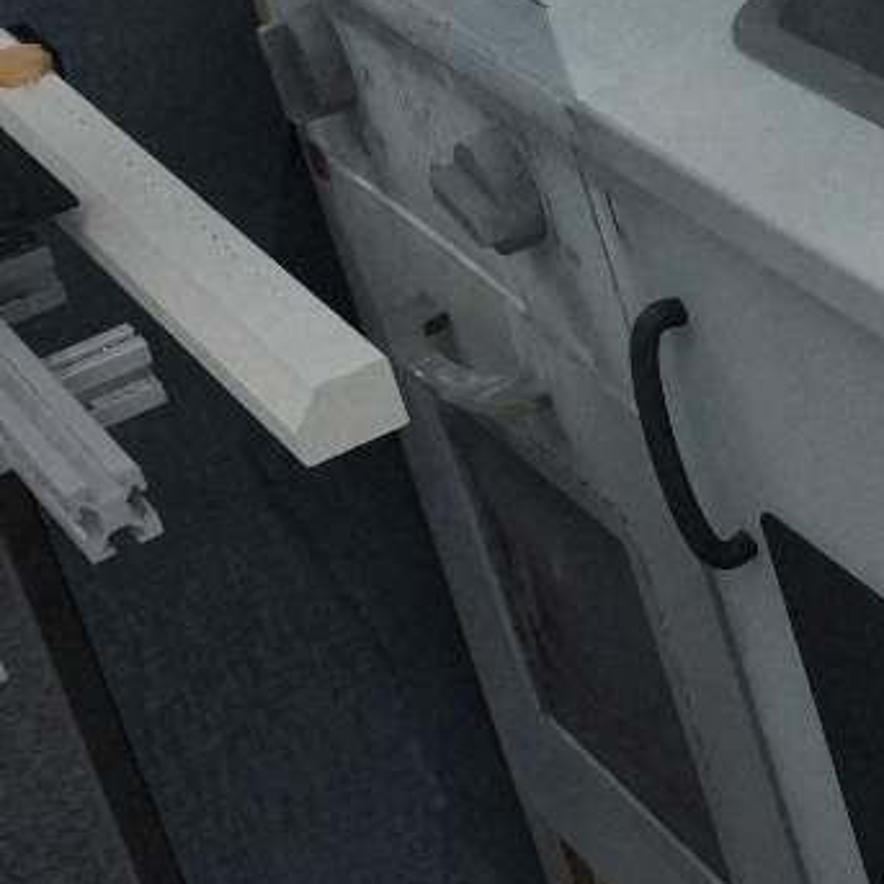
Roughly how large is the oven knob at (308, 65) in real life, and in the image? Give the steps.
Physical size ≈ 3.9 cm
Edge pixels: (290, 13), (327, 115)
Size in pixels = sqrt((327 - 290)^2 + (115 - 13)^2) = 109 px
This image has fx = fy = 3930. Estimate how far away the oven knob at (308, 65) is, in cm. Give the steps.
Depth = focal length * physical size / size in pixels = 3930 * 3.9 / 109 = 140.6 cm
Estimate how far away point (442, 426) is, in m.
1.500
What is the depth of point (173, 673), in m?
1.679
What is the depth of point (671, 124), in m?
1.115
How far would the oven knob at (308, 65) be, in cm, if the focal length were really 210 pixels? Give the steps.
Depth = focal length * physical size / size in pixels = 210 * 3.9 / 109 = 7.5 cm
